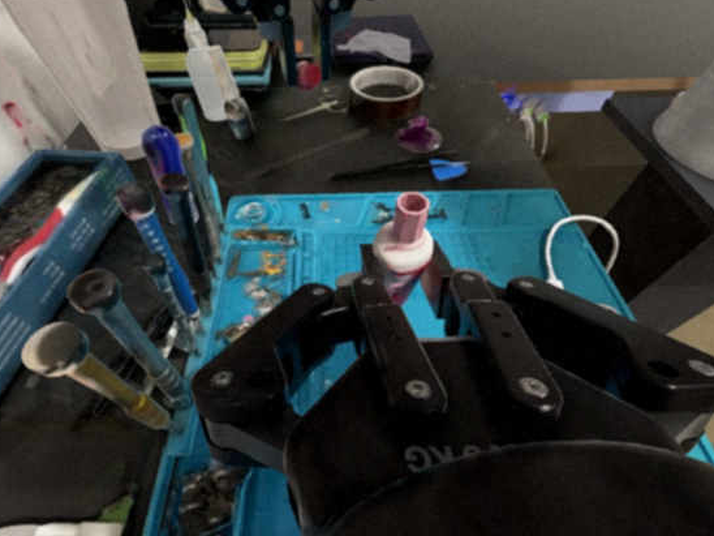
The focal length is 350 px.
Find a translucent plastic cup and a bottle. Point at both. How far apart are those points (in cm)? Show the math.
Translucent plastic cup: at (59, 18), depth ≈ 25.5 cm
Bottle: at (401, 273), depth ≈ 15.0 cm
Difference in the image plane ≈ 29.7 cm
Depth difference = 25.5 − 15.0 = 10.5 cm
Straight-line distance = √(difference in the image plane² + depth difference²) = √(29.7² + 10.5²) = 31.5 cm
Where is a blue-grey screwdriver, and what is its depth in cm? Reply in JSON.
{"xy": [104, 291], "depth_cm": 11.6}
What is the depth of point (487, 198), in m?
0.32
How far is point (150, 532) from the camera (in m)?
0.17
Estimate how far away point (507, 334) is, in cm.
9.2
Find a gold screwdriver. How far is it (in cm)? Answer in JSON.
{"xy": [68, 359], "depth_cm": 10.0}
